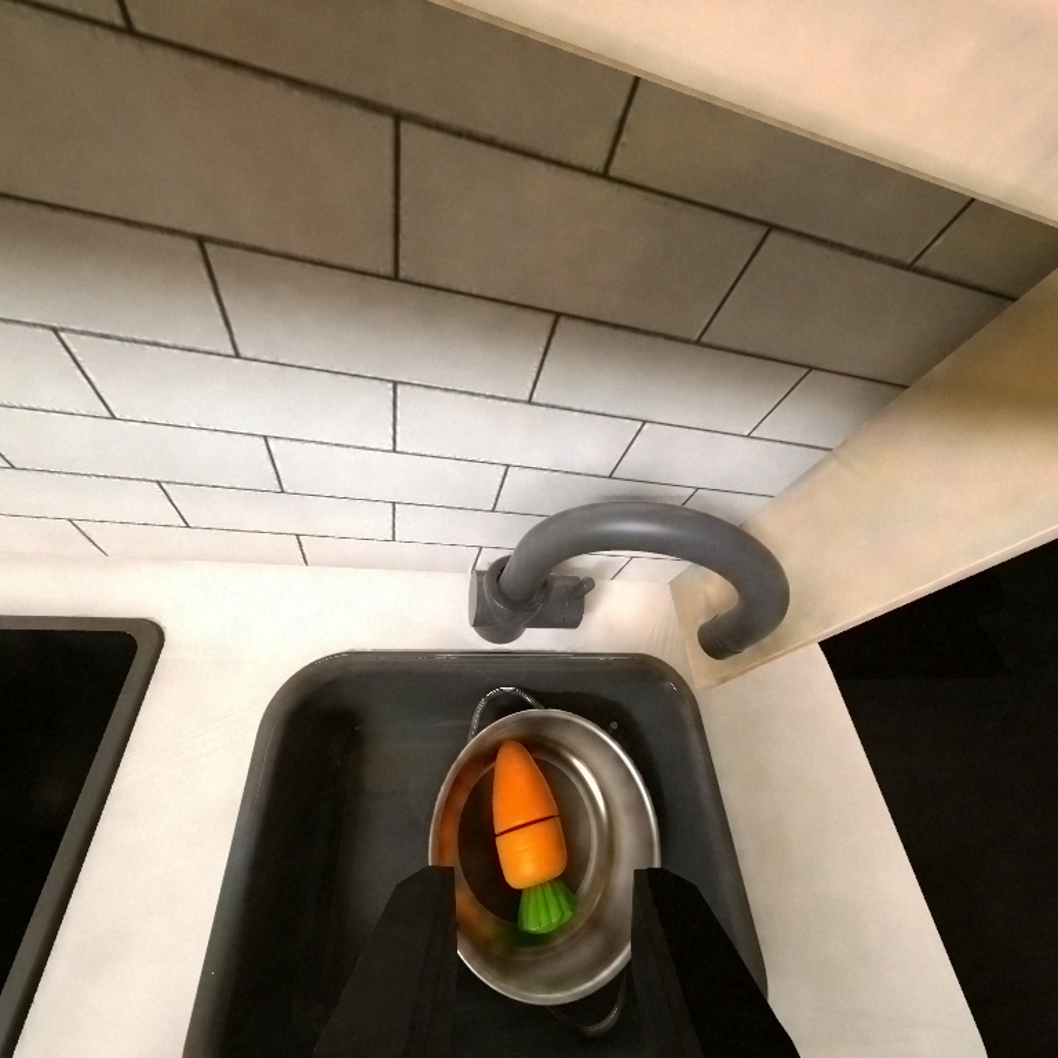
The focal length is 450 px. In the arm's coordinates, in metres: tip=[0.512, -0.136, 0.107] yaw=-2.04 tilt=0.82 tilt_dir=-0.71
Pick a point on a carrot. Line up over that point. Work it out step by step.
Carrot: at (521, 780)
Spot straight below the gripper: (450, 853)
Offset right in the picture ≈ 0.034 m
Offset up in the picture ≈ 0.035 m
Picture right, in the arm's axes = (cos(yaw), sin(yaw)) = (cos(-2.04), sin(-2.04)) = (-0.452, -0.892)
Picture up, in the arm's axes = (-sin(yaw), cos(yaw)) = (0.892, -0.452)
Move = offset right × picture right + offset up × picture up = 0.034 × (-0.452, -0.892) + 0.035 × (0.892, -0.452) = (0.016, -0.046) m
Goal = tip + move = (0.512, -0.136) + (0.016, -0.046) = (0.528, -0.182) m
Distance to move = √(0.016² + (-0.046)²) = 0.049 m
Lined up before moving (within 0.02 m)? 0.049 ≥ 0.02, so no
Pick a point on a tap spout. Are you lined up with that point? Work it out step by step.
Tap spout: at (536, 550)
Spot straight below the gripper: (450, 853)
Offset right in the picture ≈ 0.010 m
Offset up in the picture ≈ 0.113 m
Picture right, in the arm's axes = (cos(yaw), sin(yaw)) = (cos(-2.04), sin(-2.04)) = (-0.452, -0.892)
Picture up, in the arm's axes = (-sin(yaw), cos(yaw)) = (0.892, -0.452)
Move = offset right × picture right + offset up × picture up = 0.010 × (-0.452, -0.892) + 0.113 × (0.892, -0.452) = (0.096, -0.060) m
Goal = tip + move = (0.512, -0.136) + (0.096, -0.060) = (0.608, -0.196) m
Distance to move = √(0.096² + (-0.060)²) = 0.113 m
Lined up (within 0.02 m)? 0.113 ≥ 0.02, so no
